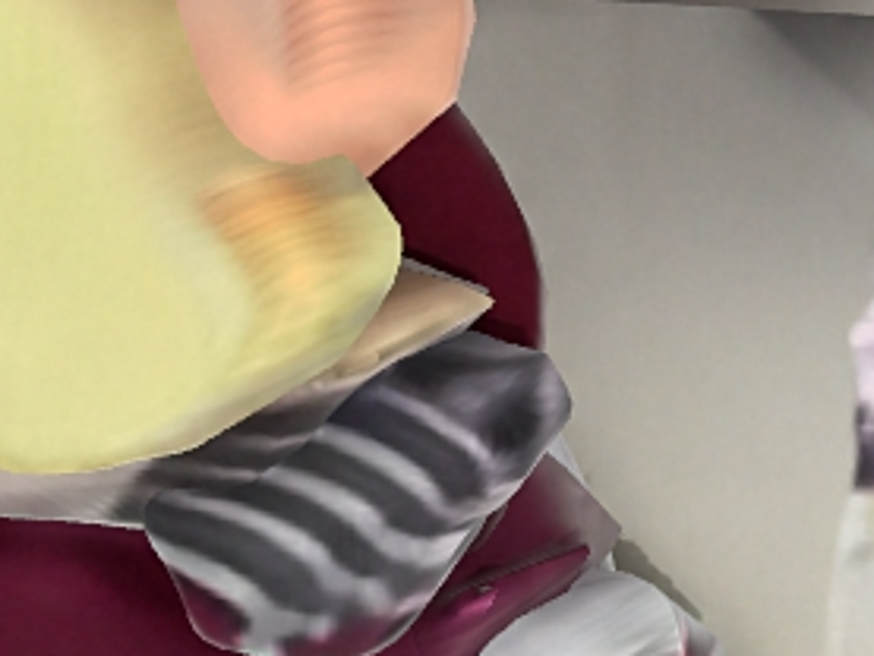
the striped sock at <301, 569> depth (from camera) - 0.193 m.
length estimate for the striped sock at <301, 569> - 0.050 m.
